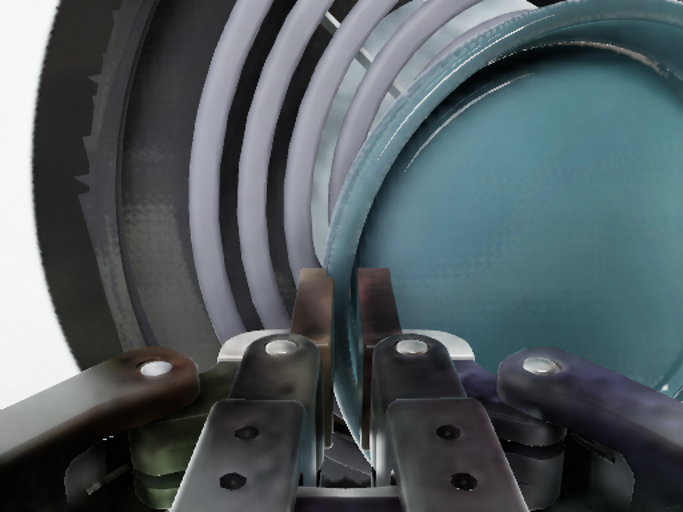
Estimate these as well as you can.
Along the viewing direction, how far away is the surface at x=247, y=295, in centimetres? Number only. 22
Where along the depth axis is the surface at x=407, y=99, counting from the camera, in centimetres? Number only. 15
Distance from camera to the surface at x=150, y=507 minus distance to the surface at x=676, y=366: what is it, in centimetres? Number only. -9
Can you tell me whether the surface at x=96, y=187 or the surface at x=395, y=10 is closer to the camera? surface at x=96, y=187
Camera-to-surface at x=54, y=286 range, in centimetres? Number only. 18
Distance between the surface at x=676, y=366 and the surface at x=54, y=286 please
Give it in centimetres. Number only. 17
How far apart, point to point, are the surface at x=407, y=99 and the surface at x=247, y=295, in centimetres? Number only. 9
